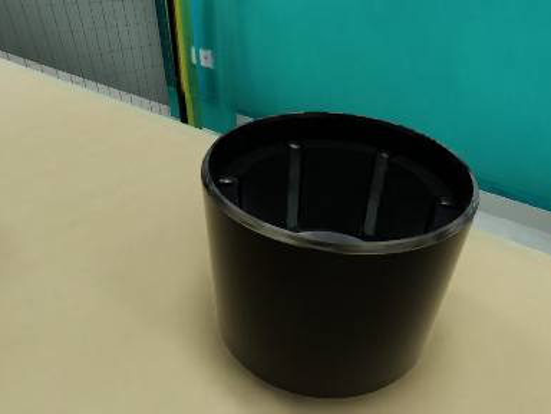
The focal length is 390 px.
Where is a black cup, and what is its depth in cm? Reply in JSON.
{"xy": [347, 207], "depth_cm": 14.4}
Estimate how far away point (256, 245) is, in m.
0.08
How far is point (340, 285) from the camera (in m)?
0.08
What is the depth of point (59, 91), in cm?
27.6
